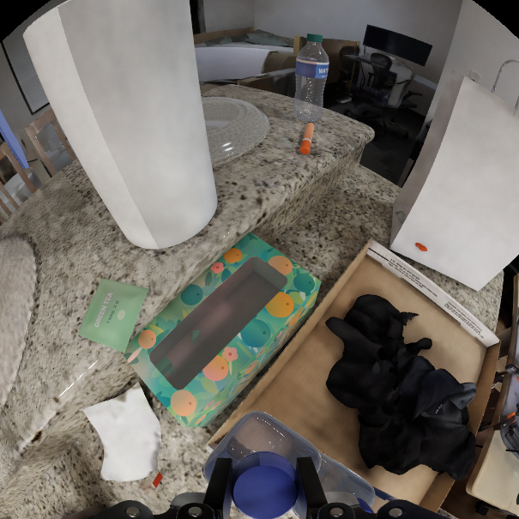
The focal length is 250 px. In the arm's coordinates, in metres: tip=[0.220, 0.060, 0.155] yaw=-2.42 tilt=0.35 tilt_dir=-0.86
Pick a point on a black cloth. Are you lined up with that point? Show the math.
Black cloth: pixel (419, 446)
Going straight down, the gripper lands at: (262, 440)
Gap right in the picture ≈ 0.201 m
Gap up in the picture ≈ -0.035 m
Picture right, in the arm's axes = (cos(yaw), sin(yaw)) = (cos(-2.42), sin(-2.42)) = (-0.751, -0.661)
Picture up, in the arm's axes = (-sin(yaw), cos(yaw)) = (0.661, -0.751)
Move = gap right * picture right + gap up * picture up = 0.201 * (-0.751, -0.661) + (-0.035) * (0.661, -0.751) = (-0.174, -0.107) m
Goal = tip + move = (0.220, 0.060) + (-0.174, -0.107) = (0.046, -0.047) m
Length of the move = sqrt((-0.174)^2 + (-0.107)^2) = 0.204 m
Lined up (within 0.02 m)? 0.204 >= 0.02, so no
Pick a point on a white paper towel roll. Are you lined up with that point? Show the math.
White paper towel roll: pixel (128, 138)
Going straight down, the gripper lands at: (262, 440)
Gap right in the picture ≈ -0.106 m
Gap up in the picture ≈ 0.211 m
Picture right, in the arm's axes = (cos(yaw), sin(yaw)) = (cos(-2.42), sin(-2.42)) = (-0.751, -0.661)
Picture up, in the arm's axes = (-sin(yaw), cos(yaw)) = (0.661, -0.751)
Move = gap right * picture right + gap up * picture up = -0.106 * (-0.751, -0.661) + 0.211 * (0.661, -0.751) = (0.219, -0.088) m
Goal = tip + move = (0.220, 0.060) + (0.219, -0.088) = (0.439, -0.028) m
Length of the move = sqrt(0.219^2 + (-0.088)^2) = 0.236 m
Lined up (within 0.02 m)? 0.236 >= 0.02, so no
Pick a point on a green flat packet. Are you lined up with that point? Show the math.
Green flat packet: pixel (114, 297)
Going straight down, the gripper lands at: (262, 440)
Gap right in the picture ≈ -0.170 m
Gap up in the picture ≈ 0.144 m
Picture right, in the arm's axes = (cos(yaw), sin(yaw)) = (cos(-2.42), sin(-2.42)) = (-0.751, -0.661)
Picture up, in the arm's axes = (-sin(yaw), cos(yaw)) = (0.661, -0.751)
Move = gap right * picture right + gap up * picture up = -0.170 * (-0.751, -0.661) + 0.144 * (0.661, -0.751) = (0.223, 0.004) m
Goal = tip + move = (0.220, 0.060) + (0.223, 0.004) = (0.443, 0.064) m
Length of the move = sqrt(0.223^2 + 0.004^2) = 0.223 m
Lined up (within 0.02 m)? 0.223 >= 0.02, so no
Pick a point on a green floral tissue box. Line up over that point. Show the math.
Green floral tissue box: pixel (250, 302)
Going straight down, the gripper lands at: (262, 440)
Gap right in the picture ≈ -0.012 m
Gap up in the picture ≈ 0.151 m
Picture right, in the arm's axes = (cos(yaw), sin(yaw)) = (cos(-2.42), sin(-2.42)) = (-0.751, -0.661)
Picture up, in the arm's axes = (-sin(yaw), cos(yaw)) = (0.661, -0.751)
Move = gap right * picture right + gap up * picture up = -0.012 * (-0.751, -0.661) + 0.151 * (0.661, -0.751) = (0.109, -0.105) m
Goal = tip + move = (0.220, 0.060) + (0.109, -0.105) = (0.329, -0.045) m
Length of the move = sqrt(0.109^2 + (-0.105)^2) = 0.151 m
Lined up already (within 0.02 m)? 0.151 >= 0.02, so no
